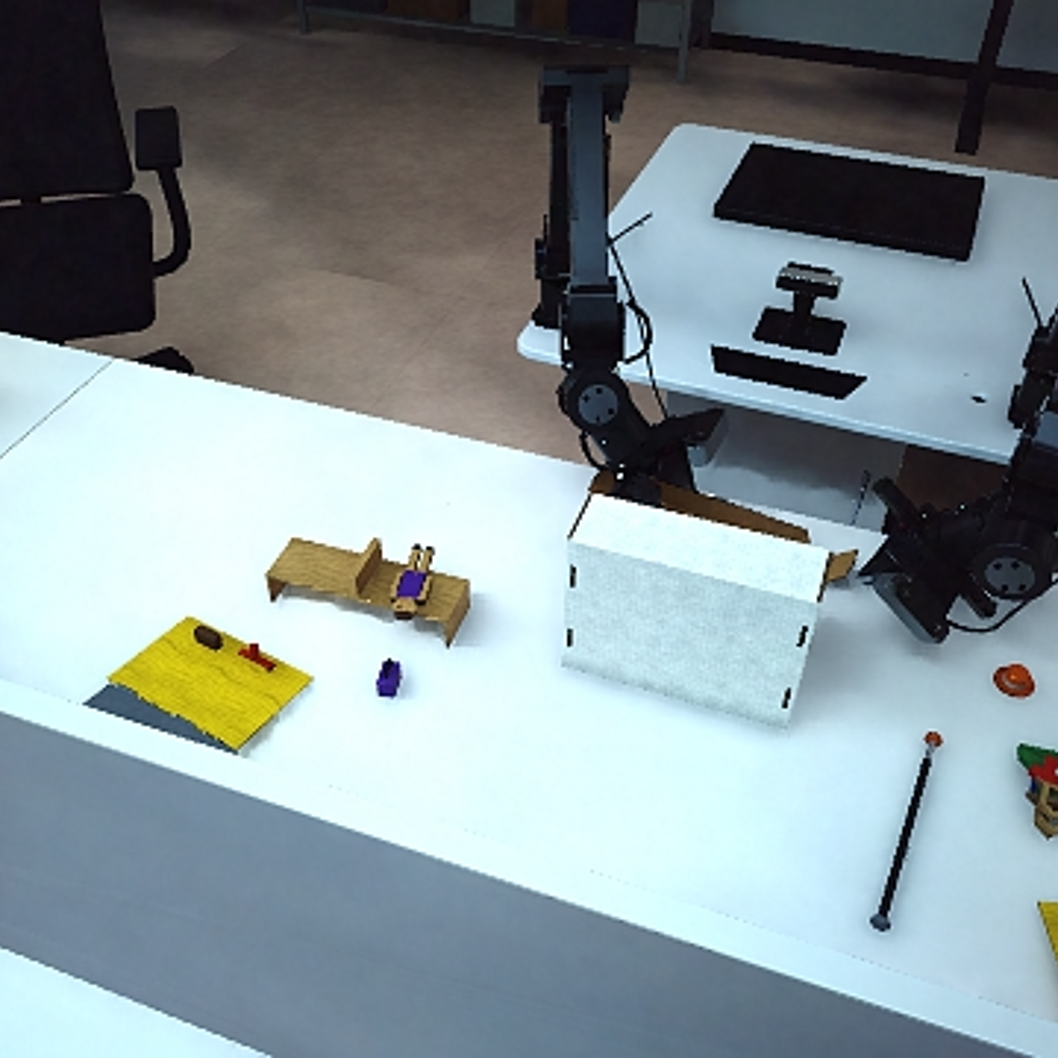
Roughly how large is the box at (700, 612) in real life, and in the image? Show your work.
Actual size ≈ 22.8 cm
Opposite edges: (564, 578), (810, 640)
Size in pixels = √((810 − 564)² + (640 − 578)²) = 254 px
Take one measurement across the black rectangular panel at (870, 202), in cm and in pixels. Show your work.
Actual size ≈ 37.5 cm
Opposite edges: (732, 179), (978, 220)
Size in pixels = √((978 − 732)² + (220 − 179)²) = 249 px
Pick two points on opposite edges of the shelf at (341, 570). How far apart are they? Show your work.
Actual size ≈ 12.3 cm
Opposite edges: (270, 567), (396, 573)
Size in pixels = √((396 − 270)² + (573 − 567)²) = 126 px
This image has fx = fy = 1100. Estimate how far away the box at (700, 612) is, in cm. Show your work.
Depth = focal length × actual size ÷ size in pixels = 1100 × 22.8 ÷ 254 = 98.7 cm
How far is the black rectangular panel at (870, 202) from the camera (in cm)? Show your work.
Depth = focal length × actual size ÷ size in pixels = 1100 × 37.5 ÷ 249 = 165.7 cm
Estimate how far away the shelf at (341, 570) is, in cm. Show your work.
Depth = focal length × actual size ÷ size in pixels = 1100 × 12.3 ÷ 126 = 107.4 cm
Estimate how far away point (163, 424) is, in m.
1.318
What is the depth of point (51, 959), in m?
0.783
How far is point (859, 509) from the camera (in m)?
1.609
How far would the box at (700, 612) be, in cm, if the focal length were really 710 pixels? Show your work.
Depth = focal length × actual size ÷ size in pixels = 710 × 22.8 ÷ 254 = 63.7 cm
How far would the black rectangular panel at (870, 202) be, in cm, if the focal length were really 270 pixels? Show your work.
Depth = focal length × actual size ÷ size in pixels = 270 × 37.5 ÷ 249 = 40.7 cm
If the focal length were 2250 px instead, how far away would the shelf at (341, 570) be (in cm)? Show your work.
Depth = focal length × actual size ÷ size in pixels = 2250 × 12.3 ÷ 126 = 219.6 cm
